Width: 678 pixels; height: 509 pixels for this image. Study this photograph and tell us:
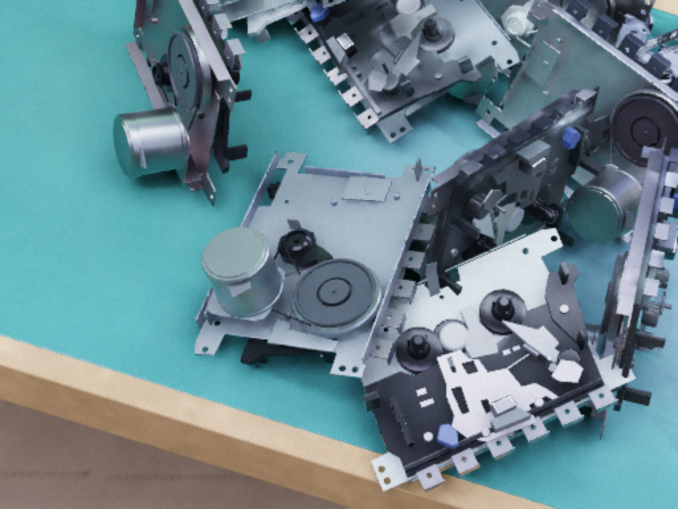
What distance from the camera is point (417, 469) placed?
1.842ft

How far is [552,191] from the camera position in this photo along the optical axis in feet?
2.147

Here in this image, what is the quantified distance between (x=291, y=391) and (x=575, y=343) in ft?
0.425

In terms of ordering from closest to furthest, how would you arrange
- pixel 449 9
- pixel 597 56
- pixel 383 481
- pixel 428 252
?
1. pixel 383 481
2. pixel 428 252
3. pixel 597 56
4. pixel 449 9

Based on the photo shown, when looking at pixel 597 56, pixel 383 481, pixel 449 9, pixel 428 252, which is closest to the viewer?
pixel 383 481

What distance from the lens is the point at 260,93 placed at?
696mm

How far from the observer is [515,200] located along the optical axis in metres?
0.617

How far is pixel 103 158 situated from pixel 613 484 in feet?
0.962

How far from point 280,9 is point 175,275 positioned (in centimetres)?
17.8

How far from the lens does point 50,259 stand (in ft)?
1.973

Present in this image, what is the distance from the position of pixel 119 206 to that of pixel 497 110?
216mm

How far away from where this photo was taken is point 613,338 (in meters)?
0.573

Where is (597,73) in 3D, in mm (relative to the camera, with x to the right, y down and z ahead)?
(133, -93, 661)

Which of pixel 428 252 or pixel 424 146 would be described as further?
pixel 424 146

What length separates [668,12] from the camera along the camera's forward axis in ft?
2.679

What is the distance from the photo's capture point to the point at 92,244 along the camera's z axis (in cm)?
61.2

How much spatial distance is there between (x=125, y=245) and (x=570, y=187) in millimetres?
246

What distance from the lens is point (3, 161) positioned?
0.631 m

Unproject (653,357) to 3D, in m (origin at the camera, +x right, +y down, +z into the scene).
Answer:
(0.157, 0.051, 0.642)

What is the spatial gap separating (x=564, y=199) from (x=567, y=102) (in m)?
0.101

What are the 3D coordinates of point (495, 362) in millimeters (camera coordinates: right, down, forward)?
(70, 48, 578)

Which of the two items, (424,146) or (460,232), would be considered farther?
(424,146)

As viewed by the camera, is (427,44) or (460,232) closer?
(460,232)
